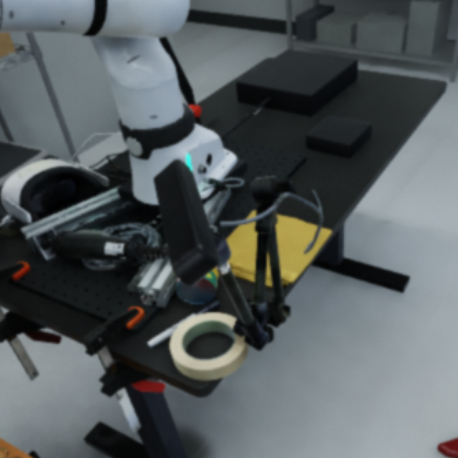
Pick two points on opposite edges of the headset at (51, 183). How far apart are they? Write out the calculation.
Real size ≈ 18.1 cm
Edges: (2, 205), (89, 168)
Size in the image = √((89 − 2)² + (205 − 168)²) = 95 px
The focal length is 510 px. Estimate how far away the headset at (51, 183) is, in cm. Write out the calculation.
Distance = focal length × real size ÷ size in the image = 510 × 18.1 ÷ 95 = 97.2 cm
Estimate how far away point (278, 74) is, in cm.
140.9
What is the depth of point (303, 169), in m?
1.143
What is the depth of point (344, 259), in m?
1.967
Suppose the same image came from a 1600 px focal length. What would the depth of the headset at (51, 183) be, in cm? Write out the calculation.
Distance = focal length × real size ÷ size in the image = 1600 × 18.1 ÷ 95 = 304.8 cm
